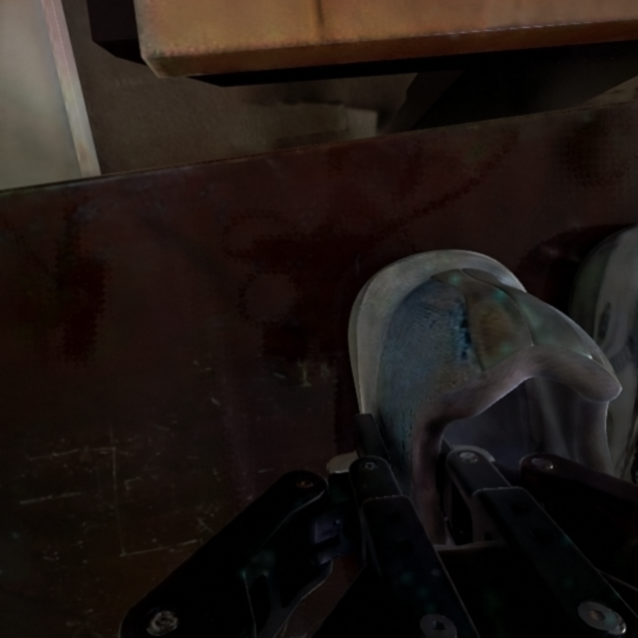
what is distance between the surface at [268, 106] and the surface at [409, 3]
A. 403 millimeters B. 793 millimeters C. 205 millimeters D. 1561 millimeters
B
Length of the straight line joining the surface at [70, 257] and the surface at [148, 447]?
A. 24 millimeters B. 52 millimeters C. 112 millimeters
C
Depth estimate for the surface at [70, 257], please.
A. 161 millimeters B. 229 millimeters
B
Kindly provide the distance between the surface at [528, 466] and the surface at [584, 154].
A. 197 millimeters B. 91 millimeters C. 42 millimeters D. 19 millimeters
A
